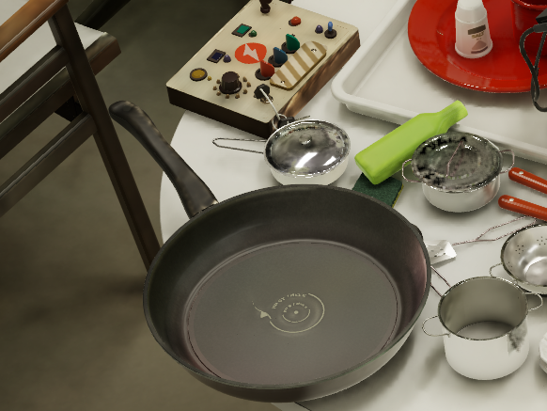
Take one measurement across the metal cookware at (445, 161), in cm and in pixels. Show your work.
Real span ≈ 10.0 cm
Endpoints: (410, 161), (498, 161)
Span in the image = 498 − 410 = 88 px
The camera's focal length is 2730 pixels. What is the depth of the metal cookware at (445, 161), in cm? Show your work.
Depth = focal length × real span / span in the image = 2730 × 10.0 / 88 = 310.2 cm
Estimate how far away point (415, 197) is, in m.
3.113
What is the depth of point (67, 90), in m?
3.777
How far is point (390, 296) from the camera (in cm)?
299.3
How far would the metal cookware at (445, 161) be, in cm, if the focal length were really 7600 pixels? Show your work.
Depth = focal length × real span / span in the image = 7600 × 10.0 / 88 = 863.6 cm
